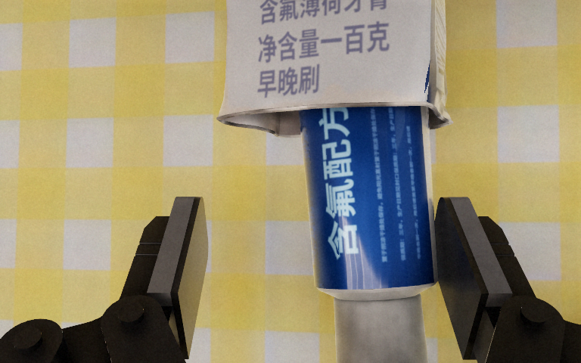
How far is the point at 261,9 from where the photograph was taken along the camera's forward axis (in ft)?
0.461

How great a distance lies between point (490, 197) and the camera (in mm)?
261

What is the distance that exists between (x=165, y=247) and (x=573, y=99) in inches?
8.29

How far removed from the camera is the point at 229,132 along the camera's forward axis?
28.5cm

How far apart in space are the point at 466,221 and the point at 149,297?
3.04 inches

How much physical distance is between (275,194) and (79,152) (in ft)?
0.361

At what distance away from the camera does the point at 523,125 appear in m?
0.259

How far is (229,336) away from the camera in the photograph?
0.280m

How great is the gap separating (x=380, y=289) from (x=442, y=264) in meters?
0.021

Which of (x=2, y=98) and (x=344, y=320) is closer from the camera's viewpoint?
(x=344, y=320)

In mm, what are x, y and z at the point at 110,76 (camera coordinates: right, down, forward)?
(-97, -57, 298)

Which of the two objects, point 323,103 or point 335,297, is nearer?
point 323,103

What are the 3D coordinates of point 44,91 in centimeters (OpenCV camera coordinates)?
(-13.5, -5.0, 30.4)

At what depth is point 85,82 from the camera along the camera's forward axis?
0.300 meters

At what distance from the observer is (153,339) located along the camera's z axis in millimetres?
106

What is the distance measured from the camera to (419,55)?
0.417ft

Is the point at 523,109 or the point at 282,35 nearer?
the point at 282,35
